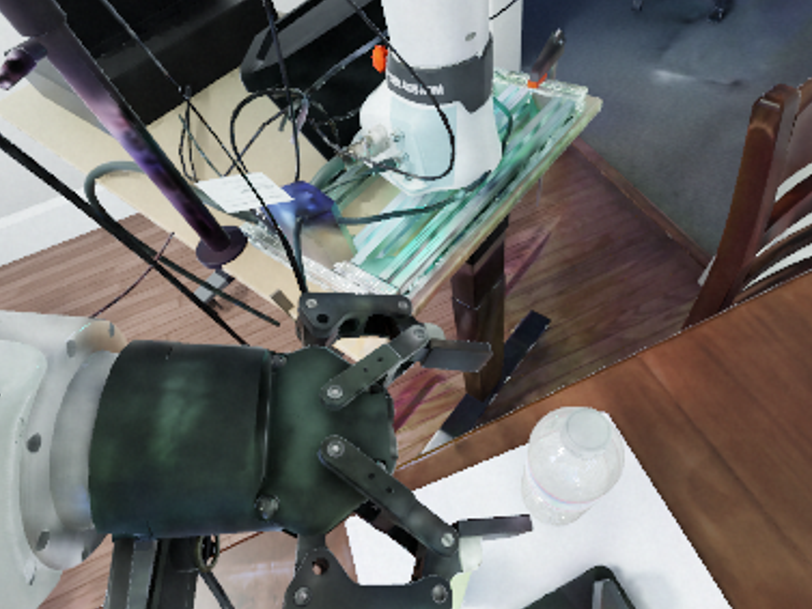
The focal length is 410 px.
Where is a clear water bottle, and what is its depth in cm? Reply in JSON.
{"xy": [571, 485], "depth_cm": 25.5}
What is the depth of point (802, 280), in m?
0.494
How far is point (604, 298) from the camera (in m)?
1.414
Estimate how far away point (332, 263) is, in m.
0.524
